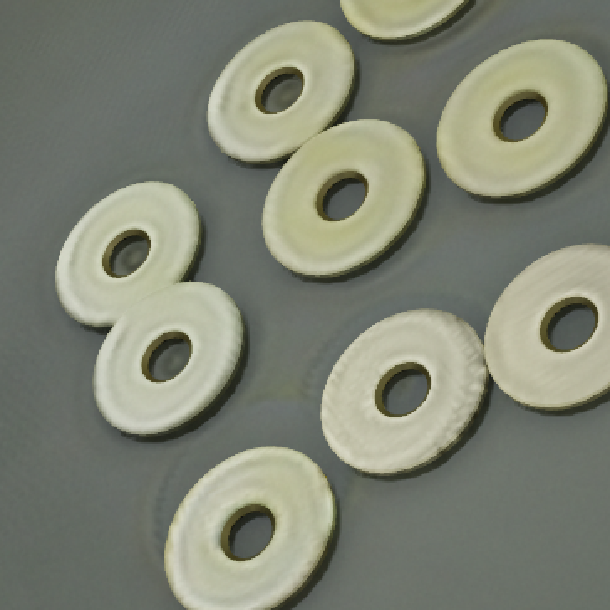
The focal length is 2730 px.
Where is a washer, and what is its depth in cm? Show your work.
Location: (235, 84)
Edges: (213, 140), (348, 42)
Span in the image = sqrt((348 - 213)**2 + (140 - 42)**2) = 167 px
Actual span ~ 3.1 cm
Distance from the camera = focal length * actual span / span in the image = 2730 * 3.1 / 167 = 50.7 cm
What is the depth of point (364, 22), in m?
0.50
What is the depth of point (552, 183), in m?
0.46
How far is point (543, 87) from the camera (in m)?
0.47
